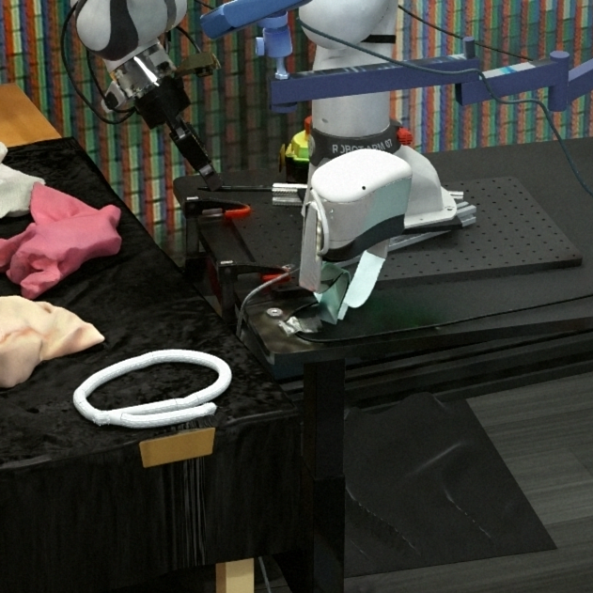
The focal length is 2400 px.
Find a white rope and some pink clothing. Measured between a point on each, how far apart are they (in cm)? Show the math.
White rope: pixel (148, 414), depth ≈ 296.5 cm
Pink clothing: pixel (76, 224), depth ≈ 333.1 cm
Difference in the image plane ≈ 29.0 cm
Depth difference = 333.1 − 296.5 = 36.6 cm
Straight-line distance = √(difference in the image plane² + depth difference²) = √(29.0² + 36.6²) = 46.7 cm
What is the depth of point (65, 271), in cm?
328.2
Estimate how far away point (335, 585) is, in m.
3.660
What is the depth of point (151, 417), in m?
2.949
